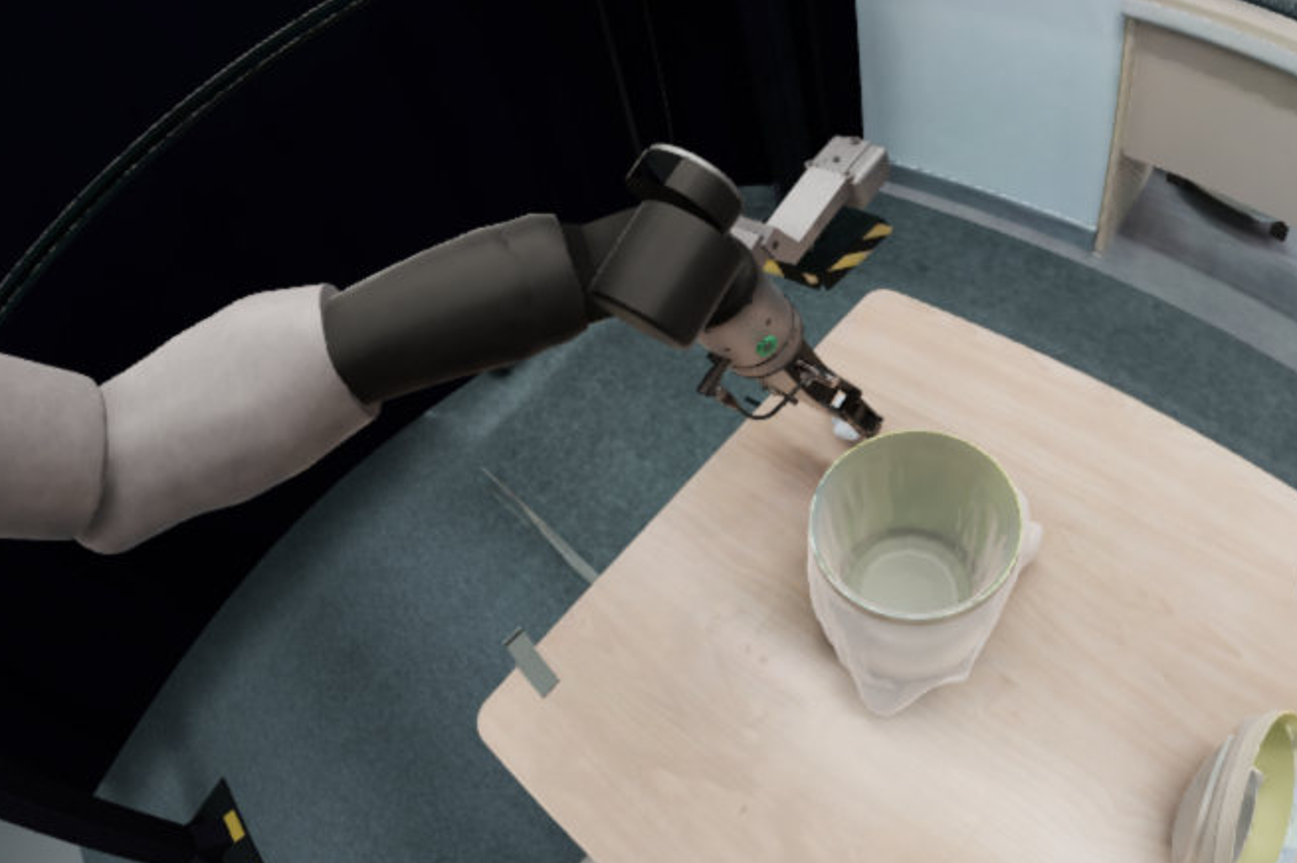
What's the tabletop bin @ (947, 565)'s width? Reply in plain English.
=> The breadth of the tabletop bin @ (947, 565) is about 15.7 centimeters.
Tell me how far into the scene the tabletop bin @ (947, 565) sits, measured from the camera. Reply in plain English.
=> Along the camera's viewing axis, the tabletop bin @ (947, 565) is 49.2 centimeters out.
